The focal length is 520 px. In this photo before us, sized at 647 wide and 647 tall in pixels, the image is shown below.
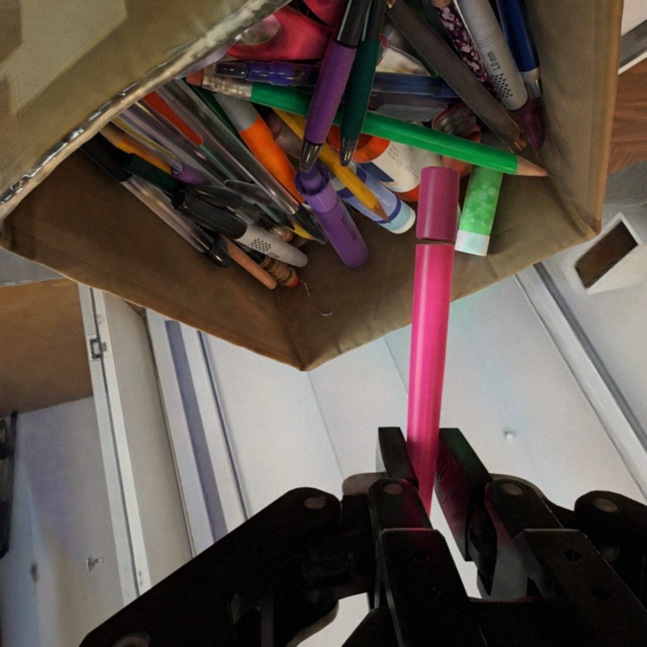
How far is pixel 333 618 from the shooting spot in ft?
0.373

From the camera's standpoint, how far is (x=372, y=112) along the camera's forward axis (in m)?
0.226

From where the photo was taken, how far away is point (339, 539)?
0.366 feet

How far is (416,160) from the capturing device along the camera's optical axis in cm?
28.2

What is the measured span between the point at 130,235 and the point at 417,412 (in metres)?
0.154

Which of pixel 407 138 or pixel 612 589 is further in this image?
pixel 407 138

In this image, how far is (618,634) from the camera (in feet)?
0.240

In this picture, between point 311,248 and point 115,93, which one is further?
point 311,248

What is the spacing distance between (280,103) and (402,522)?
17.2 centimetres

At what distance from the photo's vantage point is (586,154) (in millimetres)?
240

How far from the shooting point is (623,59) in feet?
1.013

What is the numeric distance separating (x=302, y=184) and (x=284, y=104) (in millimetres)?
51

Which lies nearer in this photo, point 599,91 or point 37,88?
point 37,88

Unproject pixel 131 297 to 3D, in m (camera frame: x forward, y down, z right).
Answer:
(0.215, -0.011, -0.079)

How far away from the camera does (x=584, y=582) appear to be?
3.28 inches

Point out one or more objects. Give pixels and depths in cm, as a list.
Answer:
- clear pen (254, 167): 23.7 cm
- small green glue stick (490, 184): 30.7 cm
- purple pen (326, 87): 19.9 cm
- pink marker (433, 371): 14.8 cm
- blue-purple pen (284, 78): 19.9 cm

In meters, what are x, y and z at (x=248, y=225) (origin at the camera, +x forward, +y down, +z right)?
(0.292, -0.055, -0.042)

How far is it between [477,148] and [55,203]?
183mm
